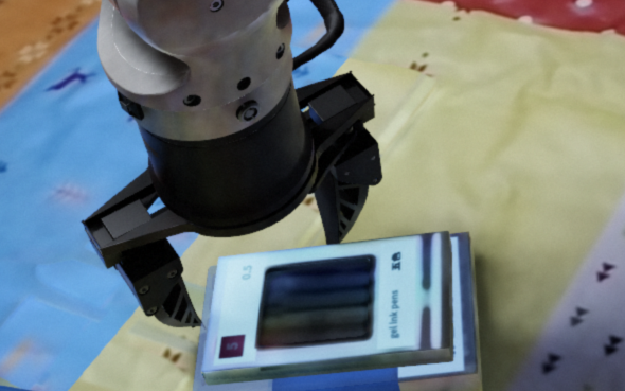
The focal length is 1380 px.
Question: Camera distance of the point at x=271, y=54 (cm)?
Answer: 54.7 cm.

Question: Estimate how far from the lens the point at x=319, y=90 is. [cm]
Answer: 66.5 cm.

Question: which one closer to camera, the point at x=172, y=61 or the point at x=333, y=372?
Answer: The point at x=172, y=61.

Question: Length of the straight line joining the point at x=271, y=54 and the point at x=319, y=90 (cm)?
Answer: 11.9 cm.

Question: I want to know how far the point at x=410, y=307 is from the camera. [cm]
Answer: 66.7 cm.

